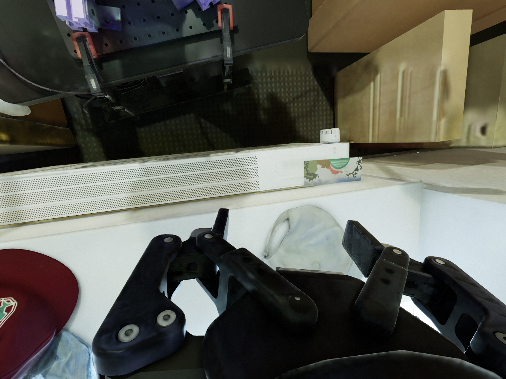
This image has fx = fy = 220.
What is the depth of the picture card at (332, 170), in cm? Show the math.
Actual span ≈ 7.6 cm
Edge pixels: (332, 159), (333, 183)
Apparent span = √((333 - 332)² + (183 - 159)²) = 24 px
Distance from the camera = focal length × actual span / apparent span = 220 × 7.6 / 24 = 69.7 cm
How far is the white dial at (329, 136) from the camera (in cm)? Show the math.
Actual span ≈ 5.9 cm
Edge pixels: (320, 136), (339, 136)
Apparent span = 339 - 320 = 19 px
Distance from the camera = focal length × actual span / apparent span = 220 × 5.9 / 19 = 68.3 cm
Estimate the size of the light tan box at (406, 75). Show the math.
Actual span ≈ 61.7 cm
Edge pixels: (333, 77), (466, 75)
Apparent span = √((466 - 333)² + (77 - 75)²) = 133 px
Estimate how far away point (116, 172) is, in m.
0.557
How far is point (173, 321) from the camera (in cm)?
6.4
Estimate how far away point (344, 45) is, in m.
1.100
